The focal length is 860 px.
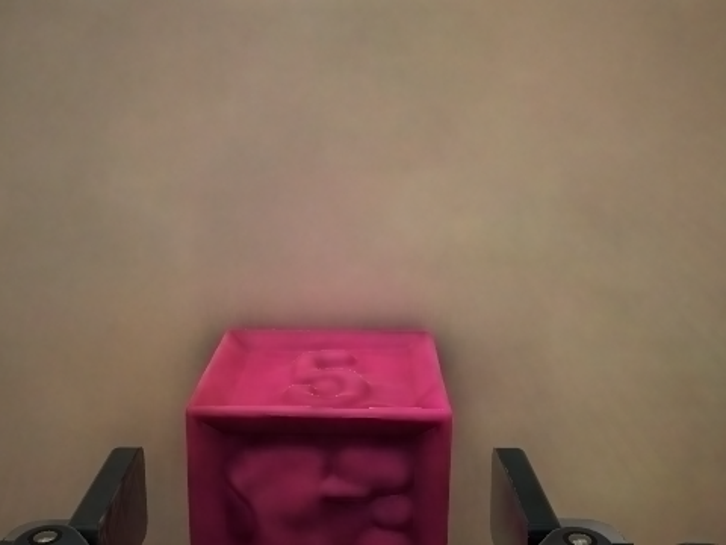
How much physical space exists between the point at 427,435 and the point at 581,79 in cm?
9.7

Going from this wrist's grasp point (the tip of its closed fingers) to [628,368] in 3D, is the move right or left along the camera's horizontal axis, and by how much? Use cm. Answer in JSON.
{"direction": "right", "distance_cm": 8.1}

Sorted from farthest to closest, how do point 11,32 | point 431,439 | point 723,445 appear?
point 723,445 > point 11,32 > point 431,439

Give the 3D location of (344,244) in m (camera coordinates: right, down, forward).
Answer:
(-0.005, -0.007, 0.220)

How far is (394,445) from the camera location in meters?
0.178

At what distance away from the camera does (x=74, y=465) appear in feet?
0.763

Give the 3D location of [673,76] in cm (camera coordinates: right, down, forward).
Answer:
(7.6, -4.8, 21.2)

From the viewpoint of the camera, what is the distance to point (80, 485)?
23.4 cm

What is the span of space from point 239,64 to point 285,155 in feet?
0.081

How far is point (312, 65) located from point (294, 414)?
3.45 inches

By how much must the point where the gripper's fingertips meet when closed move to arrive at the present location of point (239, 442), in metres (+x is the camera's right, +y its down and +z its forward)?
(-0.015, -0.011, -0.026)

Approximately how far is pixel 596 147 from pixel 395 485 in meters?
0.099

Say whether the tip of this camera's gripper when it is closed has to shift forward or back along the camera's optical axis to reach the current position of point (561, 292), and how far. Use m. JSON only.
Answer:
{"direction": "forward", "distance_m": 0.020}

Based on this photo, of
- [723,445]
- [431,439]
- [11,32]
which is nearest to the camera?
[431,439]

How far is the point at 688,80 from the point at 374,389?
0.108m

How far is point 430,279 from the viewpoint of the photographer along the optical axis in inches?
8.77

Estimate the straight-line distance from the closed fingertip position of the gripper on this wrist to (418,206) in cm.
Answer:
6.9

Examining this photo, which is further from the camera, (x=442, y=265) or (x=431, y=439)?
(x=442, y=265)

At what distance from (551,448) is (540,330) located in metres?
0.034

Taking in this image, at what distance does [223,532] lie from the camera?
0.181 metres

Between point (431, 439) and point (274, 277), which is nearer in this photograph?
point (431, 439)

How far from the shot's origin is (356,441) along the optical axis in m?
0.178

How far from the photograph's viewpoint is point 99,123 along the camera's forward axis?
21.2 centimetres

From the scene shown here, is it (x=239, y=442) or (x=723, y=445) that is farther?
(x=723, y=445)

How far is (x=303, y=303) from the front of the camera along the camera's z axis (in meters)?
0.224

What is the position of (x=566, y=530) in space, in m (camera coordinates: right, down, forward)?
(0.036, 0.045, 0.152)

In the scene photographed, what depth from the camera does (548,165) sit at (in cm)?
21.7
